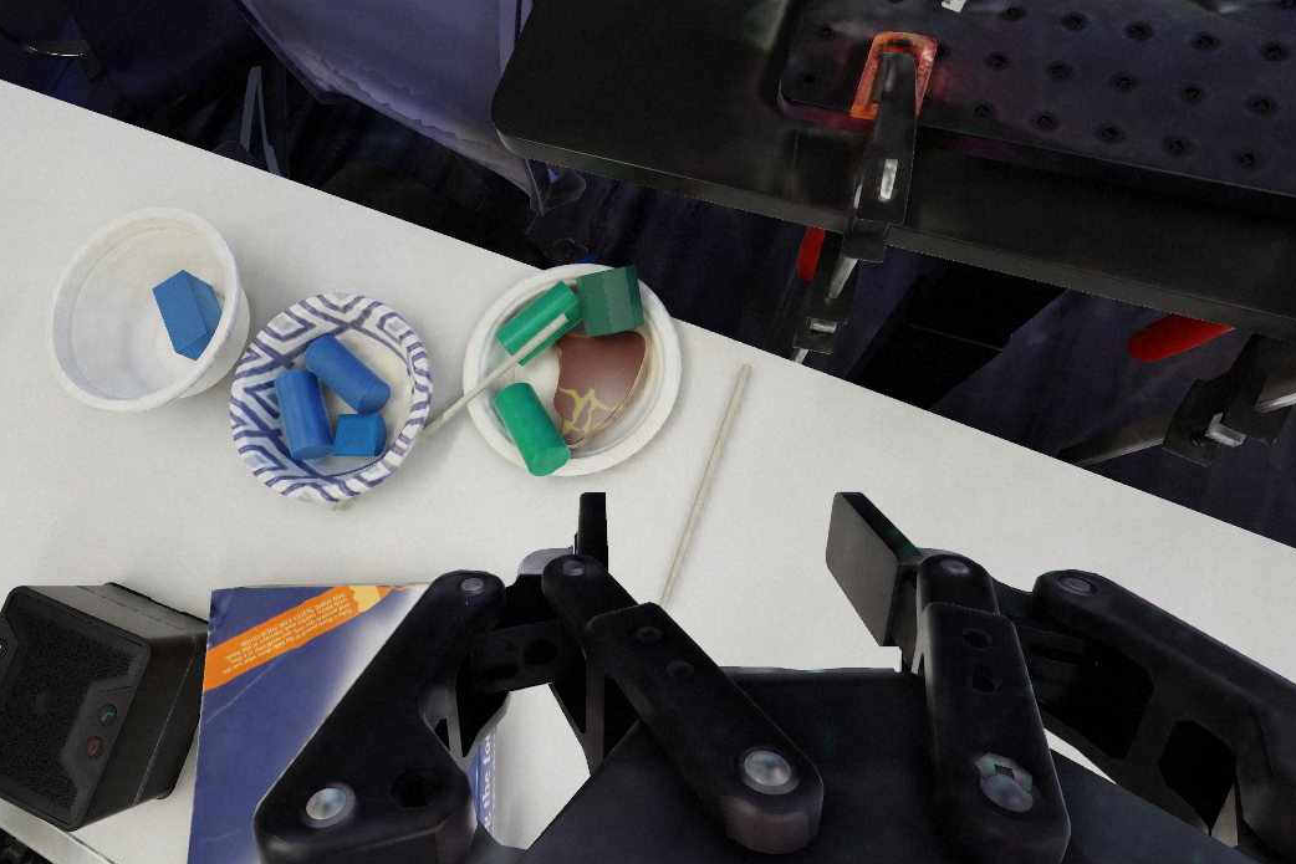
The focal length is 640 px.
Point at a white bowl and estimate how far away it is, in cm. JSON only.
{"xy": [112, 305], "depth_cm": 50.2}
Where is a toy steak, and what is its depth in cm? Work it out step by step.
Position in the image: (592, 407)
Endpoints: (557, 389), (635, 389)
Apparent size = 635 - 557 = 78 px
Actual size ~ 5.4 cm
Distance from the camera = focal length * actual size / apparent size = 640 * 5.4 / 78 = 44.3 cm
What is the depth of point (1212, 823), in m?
0.090
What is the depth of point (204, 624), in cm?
46.2
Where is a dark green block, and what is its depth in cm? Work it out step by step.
Position in the image: (611, 315)
Endpoints: (605, 271), (617, 332)
Apparent size = sqrt((617 - 605)**2 + (332 - 271)**2) = 62 px
Actual size ~ 4.0 cm
Distance from the camera = focal length * actual size / apparent size = 640 * 4.0 / 62 = 41.3 cm
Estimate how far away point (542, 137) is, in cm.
33.2
